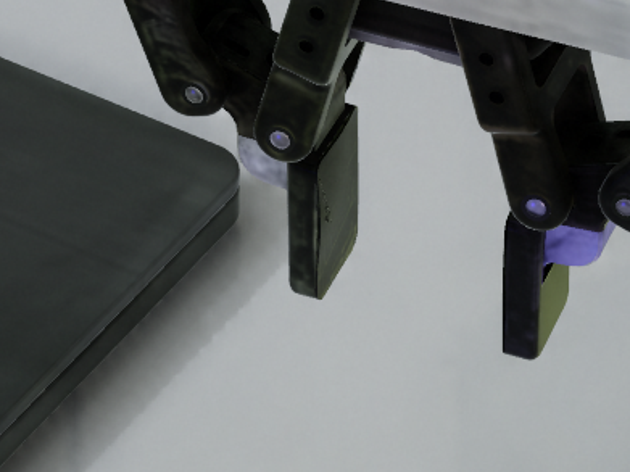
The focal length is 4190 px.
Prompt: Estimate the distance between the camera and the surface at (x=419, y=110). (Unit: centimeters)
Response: Around 109.2 centimetres.

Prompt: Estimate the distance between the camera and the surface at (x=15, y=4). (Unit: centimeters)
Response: Around 112.4 centimetres.

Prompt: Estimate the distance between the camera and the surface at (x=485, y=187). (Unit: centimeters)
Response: Around 106.9 centimetres.

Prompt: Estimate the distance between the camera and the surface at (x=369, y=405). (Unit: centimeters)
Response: Around 100.8 centimetres.

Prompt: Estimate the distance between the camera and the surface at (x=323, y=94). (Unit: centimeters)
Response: Around 81.5 centimetres.

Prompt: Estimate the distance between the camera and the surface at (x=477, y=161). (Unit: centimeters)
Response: Around 107.7 centimetres.

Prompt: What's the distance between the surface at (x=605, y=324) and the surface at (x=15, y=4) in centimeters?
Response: About 19.7 centimetres apart.

